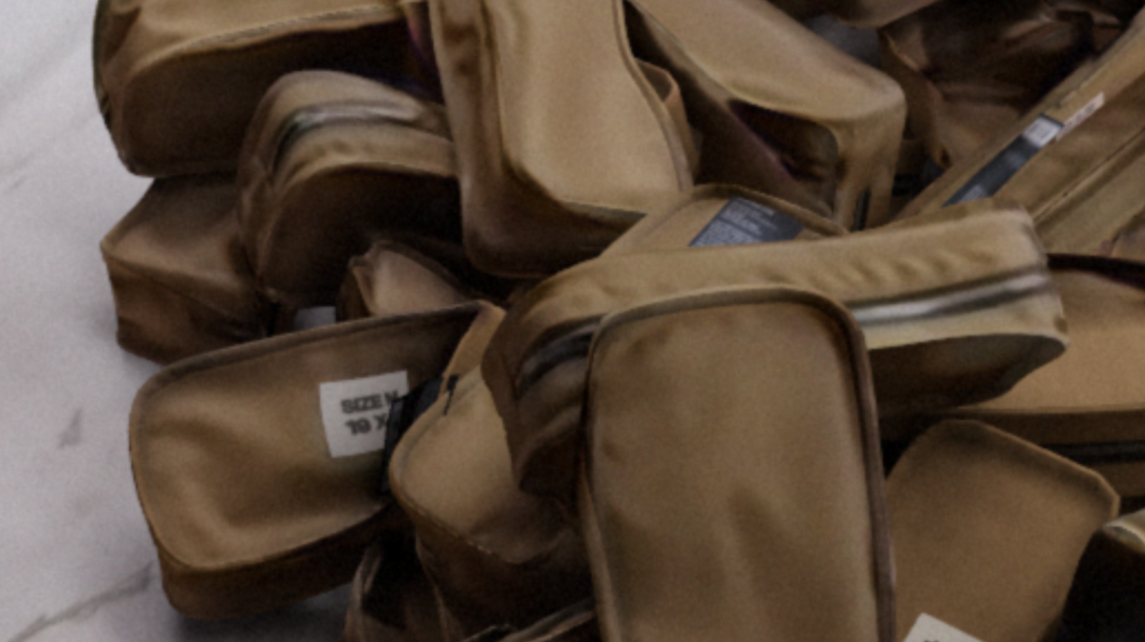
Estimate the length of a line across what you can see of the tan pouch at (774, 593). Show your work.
Real span ≈ 9.2 cm
Opposite edges: (600, 626), (895, 571)
Span in pixels = sqrt((895 - 600)^2 + (626 - 571)^2) = 300 px
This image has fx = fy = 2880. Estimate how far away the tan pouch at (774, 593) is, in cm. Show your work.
Depth = focal length * real span / span in pixels = 2880 * 9.2 / 300 = 88.3 cm
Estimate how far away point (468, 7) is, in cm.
119.3
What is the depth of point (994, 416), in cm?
101.1
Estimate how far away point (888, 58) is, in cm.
136.2
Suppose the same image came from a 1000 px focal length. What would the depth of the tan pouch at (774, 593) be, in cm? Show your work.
Depth = focal length * real span / span in pixels = 1000 * 9.2 / 300 = 30.7 cm
